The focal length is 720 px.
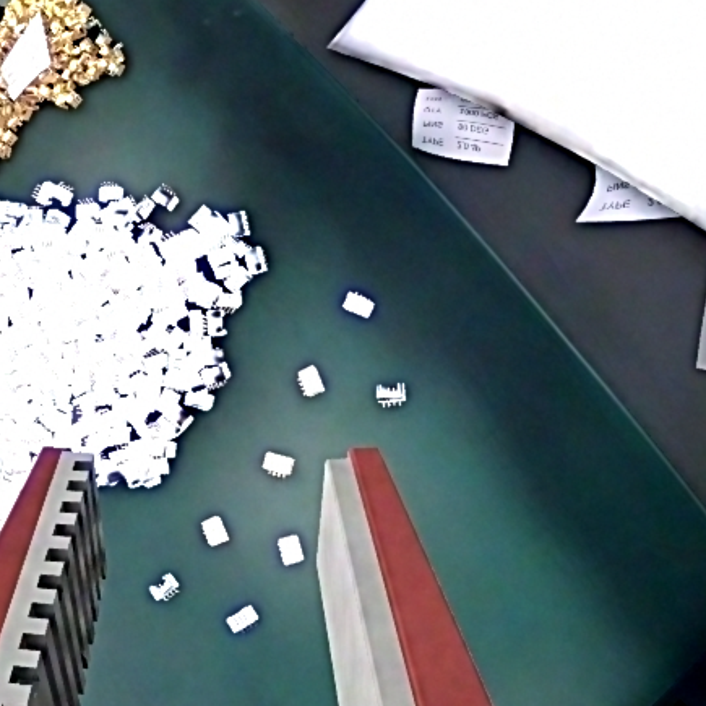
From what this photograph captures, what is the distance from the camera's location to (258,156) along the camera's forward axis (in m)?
0.312

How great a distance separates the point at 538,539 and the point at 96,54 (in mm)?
318

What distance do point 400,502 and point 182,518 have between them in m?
0.225

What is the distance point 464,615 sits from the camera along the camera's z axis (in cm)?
26.0

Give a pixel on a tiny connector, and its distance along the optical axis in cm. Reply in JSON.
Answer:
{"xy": [140, 262], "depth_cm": 29.8}

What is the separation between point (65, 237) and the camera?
1.010 feet

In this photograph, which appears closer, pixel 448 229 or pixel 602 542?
pixel 602 542

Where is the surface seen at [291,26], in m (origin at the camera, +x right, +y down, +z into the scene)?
(-0.027, -0.159, 0.328)

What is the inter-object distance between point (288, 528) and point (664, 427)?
149 millimetres

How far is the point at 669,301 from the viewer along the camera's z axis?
0.889ft

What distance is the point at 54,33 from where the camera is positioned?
345 millimetres

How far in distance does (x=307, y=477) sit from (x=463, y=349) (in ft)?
0.254

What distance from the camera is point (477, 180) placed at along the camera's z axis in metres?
0.296

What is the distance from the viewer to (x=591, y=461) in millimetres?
261

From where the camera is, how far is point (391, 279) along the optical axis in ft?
0.950

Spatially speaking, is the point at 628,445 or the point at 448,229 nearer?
the point at 628,445

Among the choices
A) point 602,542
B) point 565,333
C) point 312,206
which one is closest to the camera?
point 602,542

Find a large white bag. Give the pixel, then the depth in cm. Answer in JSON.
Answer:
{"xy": [701, 54], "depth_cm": 27.4}

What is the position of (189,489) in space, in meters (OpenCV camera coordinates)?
(-0.065, 0.057, 0.290)
